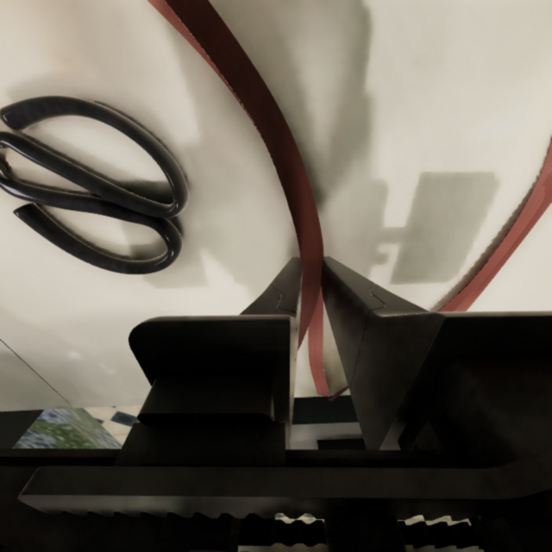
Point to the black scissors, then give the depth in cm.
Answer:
(14, 115), 9.4 cm

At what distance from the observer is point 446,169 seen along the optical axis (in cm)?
11.2

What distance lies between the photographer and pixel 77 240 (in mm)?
130

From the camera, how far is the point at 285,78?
0.095 meters

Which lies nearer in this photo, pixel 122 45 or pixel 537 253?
pixel 122 45

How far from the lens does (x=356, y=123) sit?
10.3cm

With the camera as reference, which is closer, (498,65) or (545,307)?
(498,65)

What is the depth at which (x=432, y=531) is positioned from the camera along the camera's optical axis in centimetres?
4.4

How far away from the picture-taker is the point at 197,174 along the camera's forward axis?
11.5 cm

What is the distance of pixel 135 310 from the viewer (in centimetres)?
16.3

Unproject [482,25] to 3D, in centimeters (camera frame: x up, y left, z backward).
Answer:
(9.4, -7.7, -8.6)

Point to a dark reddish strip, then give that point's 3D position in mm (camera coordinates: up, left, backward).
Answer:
[252, 91], at (58, 8, -73)

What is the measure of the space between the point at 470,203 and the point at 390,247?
0.142 ft

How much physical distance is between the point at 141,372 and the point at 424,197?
0.808ft

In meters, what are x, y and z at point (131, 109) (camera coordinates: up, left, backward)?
(0.073, 0.064, -0.101)

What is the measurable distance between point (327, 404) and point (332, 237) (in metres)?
0.219

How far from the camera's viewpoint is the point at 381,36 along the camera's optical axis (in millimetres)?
88

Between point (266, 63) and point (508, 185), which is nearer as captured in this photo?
point (266, 63)

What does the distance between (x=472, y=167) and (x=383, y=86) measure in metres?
0.059
